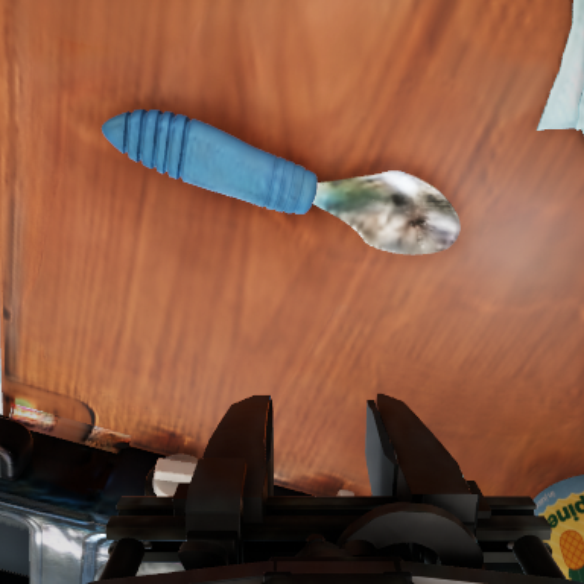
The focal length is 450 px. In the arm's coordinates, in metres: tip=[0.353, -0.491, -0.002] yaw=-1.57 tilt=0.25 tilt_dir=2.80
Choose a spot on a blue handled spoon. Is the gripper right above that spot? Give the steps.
Blue handled spoon: pixel (171, 140)
Spot straight below the gripper: (326, 318)
Offset right in the picture ≈ -0.057 m
Offset up in the picture ≈ 0.079 m
Picture right, in the arm's axes = (cos(yaw), sin(yaw)) = (cos(-1.57), sin(-1.57)) = (0.001, -1.000)
Picture up, in the arm's axes = (-sin(yaw), cos(yaw)) = (1.000, 0.001)
Move = offset right * picture right + offset up * picture up = -0.057 * (0.001, -1.000) + 0.079 * (1.000, 0.001) = (0.079, 0.057) m
Goal = tip + move = (0.353, -0.491) + (0.079, 0.057) = (0.432, -0.434) m
Length of the move = sqrt(0.079^2 + 0.057^2) = 0.097 m
Lined up (within 0.02 m)? 0.097 >= 0.02, so no
